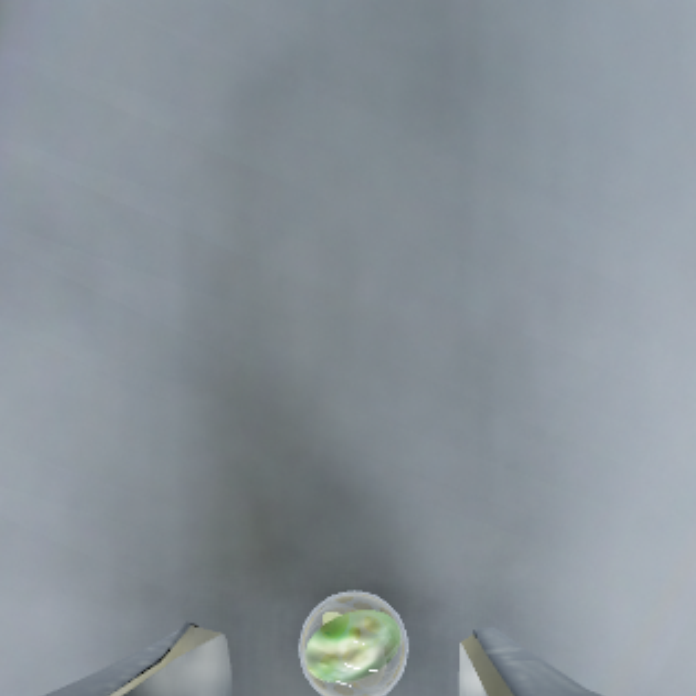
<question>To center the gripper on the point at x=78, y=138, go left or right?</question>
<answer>Left.</answer>
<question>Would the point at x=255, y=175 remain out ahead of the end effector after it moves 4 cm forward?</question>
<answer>No.</answer>
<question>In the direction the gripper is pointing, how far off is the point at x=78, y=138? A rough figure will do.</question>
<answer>3 cm.</answer>
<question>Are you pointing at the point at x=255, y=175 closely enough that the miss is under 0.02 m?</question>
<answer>No.</answer>
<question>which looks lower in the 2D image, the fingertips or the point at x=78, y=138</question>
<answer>The fingertips.</answer>
